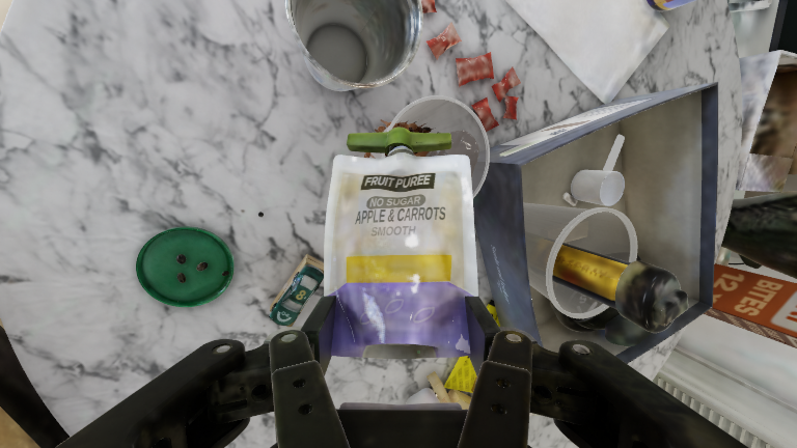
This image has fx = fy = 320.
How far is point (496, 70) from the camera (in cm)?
39.3
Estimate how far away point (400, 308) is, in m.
0.126
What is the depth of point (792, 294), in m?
0.603
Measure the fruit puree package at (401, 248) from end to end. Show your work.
Physical size ≈ 11.2 cm
Endpoints: (401, 146), (401, 358)
Size in the image = 358 - 146 = 212 px
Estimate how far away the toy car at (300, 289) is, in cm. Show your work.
Physical size ≈ 7.3 cm
Endpoints: (276, 324), (317, 267)
Size in the image = √((317 - 276)² + (324 - 267)²) = 70 px
Distance from the camera = focal length · physical size / size in the image = 320 · 7.3 / 70 = 33.4 cm
